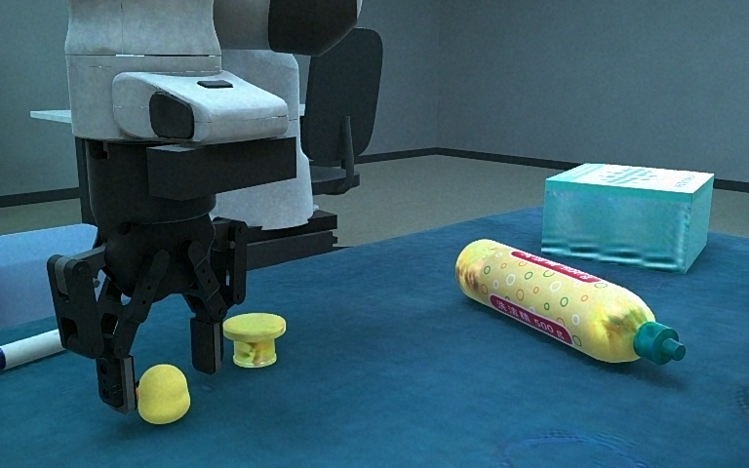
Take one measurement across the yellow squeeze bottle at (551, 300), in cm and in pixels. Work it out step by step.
Physical size ≈ 5.8 cm
Opposite edges: (539, 330), (565, 266)
Size in pixels = √((565 − 539)² + (330 − 266)²) = 69 px
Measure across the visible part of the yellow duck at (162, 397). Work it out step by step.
Physical size ≈ 3.7 cm
Opposite edges: (158, 364), (166, 423)
Size in pixels = √((166 − 158)² + (423 − 364)²) = 60 px
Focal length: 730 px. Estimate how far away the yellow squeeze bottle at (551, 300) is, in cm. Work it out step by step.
Depth = focal length × physical size ÷ size in pixels = 730 × 5.8 ÷ 69 = 61.4 cm
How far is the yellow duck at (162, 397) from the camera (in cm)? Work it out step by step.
Depth = focal length × physical size ÷ size in pixels = 730 × 3.7 ÷ 60 = 45.0 cm
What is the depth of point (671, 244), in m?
0.811
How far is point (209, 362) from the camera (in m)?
0.505
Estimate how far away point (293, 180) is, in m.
0.977
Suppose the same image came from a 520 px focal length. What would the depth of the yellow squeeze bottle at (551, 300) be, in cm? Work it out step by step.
Depth = focal length × physical size ÷ size in pixels = 520 × 5.8 ÷ 69 = 43.7 cm
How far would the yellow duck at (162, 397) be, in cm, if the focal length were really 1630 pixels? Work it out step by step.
Depth = focal length × physical size ÷ size in pixels = 1630 × 3.7 ÷ 60 = 100.5 cm
